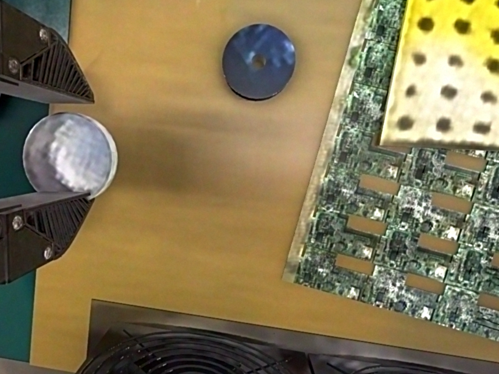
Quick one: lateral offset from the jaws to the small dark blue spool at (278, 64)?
Around 10.5 centimeters to the right.
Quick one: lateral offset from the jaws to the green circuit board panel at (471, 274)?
Around 21.7 centimeters to the right.
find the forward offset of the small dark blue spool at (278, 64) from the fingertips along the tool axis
3.3 centimeters ahead.
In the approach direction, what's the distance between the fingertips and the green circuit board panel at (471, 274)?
Around 4.8 centimeters to go.
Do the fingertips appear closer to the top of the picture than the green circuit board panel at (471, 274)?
Yes.
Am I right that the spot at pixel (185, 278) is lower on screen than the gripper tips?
Yes.
